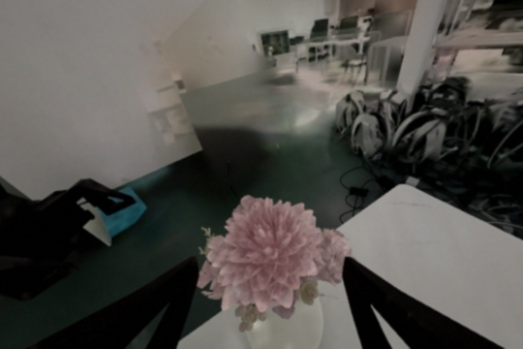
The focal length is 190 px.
the point at [28, 255] left/right from fingers (inches; positive means left) = 12
fingertip move to the point at [259, 322] (inches; use signs: + is left and down and forward) = (1, 5, 2)
the point at [28, 255] ahead of fingertips along the approach axis (inches) = 4
depth of the pink artificial flower bouquet (inches) = 4
